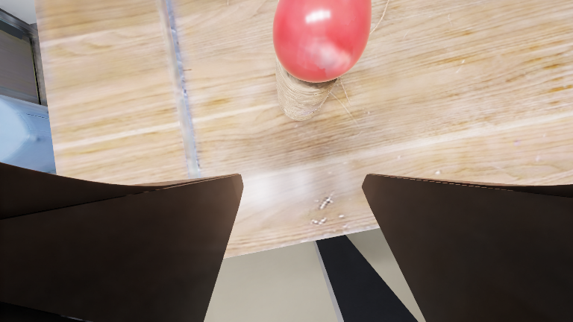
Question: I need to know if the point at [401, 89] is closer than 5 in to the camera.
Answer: No

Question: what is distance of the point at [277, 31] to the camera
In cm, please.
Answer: 12.5

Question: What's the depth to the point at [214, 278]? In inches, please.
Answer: 2.8

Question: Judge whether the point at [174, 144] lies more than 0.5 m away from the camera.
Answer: No

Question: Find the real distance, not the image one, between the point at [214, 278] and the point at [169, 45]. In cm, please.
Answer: 35.7

